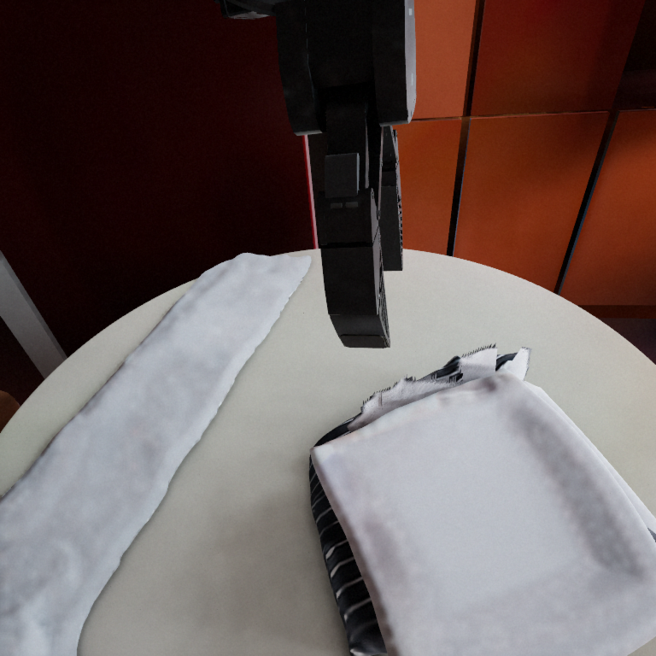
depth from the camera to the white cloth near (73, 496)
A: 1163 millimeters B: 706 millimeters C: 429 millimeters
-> C
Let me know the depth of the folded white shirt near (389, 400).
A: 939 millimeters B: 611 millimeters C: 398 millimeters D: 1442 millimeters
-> C
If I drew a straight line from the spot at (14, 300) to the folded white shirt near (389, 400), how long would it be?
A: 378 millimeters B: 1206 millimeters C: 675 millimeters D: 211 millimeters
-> B
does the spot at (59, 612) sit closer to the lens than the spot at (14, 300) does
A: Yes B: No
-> A
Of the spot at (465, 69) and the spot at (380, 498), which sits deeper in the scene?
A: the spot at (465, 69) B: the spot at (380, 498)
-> A
